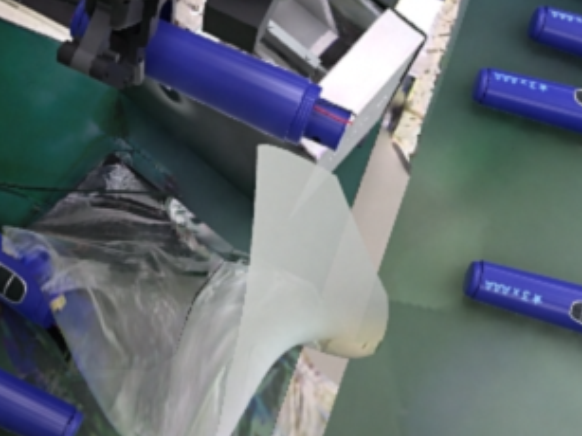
between the blue tube seen at column 294, row 101 and point column 461, row 256 which is further from camera point column 461, row 256
What depth would a depth sensor at the camera report for the translucent plastic bag seen at column 194, row 400? In mm, please. roughly 640 mm
Tell me how far into the scene point column 505, row 181 sits, measured from the camera. In mm, please. roughly 827 mm
